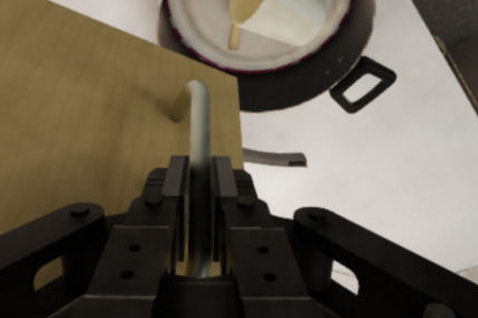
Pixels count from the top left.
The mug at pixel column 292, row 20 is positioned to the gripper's right.
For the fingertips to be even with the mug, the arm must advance 0.357 metres.
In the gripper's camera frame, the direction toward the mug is up.
